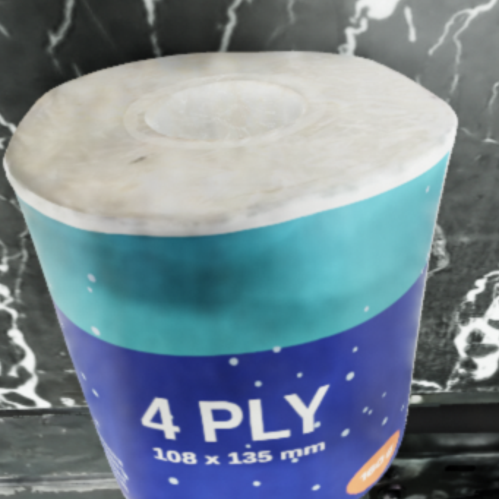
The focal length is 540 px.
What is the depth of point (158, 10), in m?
0.173
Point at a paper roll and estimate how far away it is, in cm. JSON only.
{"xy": [262, 287], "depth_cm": 10.6}
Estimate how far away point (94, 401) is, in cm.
14.1
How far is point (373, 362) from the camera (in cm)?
13.0
